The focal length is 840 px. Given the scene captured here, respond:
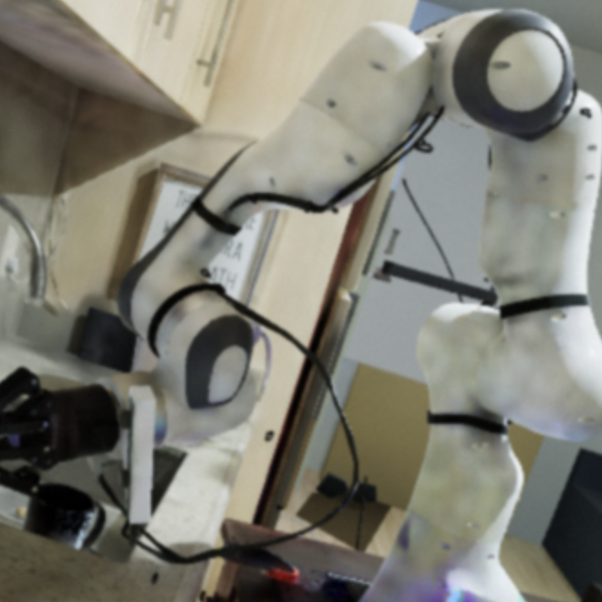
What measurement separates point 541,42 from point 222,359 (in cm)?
41.1

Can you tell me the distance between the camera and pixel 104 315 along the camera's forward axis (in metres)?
1.912

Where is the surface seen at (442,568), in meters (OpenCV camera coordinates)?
(0.156, 0.301, 0.945)

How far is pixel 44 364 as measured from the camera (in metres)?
1.762

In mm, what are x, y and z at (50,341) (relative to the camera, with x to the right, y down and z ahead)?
(-593, 96, 1937)

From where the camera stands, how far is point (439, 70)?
845 mm

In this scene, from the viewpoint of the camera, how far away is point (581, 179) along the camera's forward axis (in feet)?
2.882

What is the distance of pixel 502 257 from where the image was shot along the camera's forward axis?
0.909m

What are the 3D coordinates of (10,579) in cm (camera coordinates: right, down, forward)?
(-30.8, 29.5, 84.9)

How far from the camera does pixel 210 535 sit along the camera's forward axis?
115.2 cm

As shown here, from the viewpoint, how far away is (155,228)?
1898mm

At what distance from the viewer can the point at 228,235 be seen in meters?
0.944

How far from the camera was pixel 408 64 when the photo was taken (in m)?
0.822
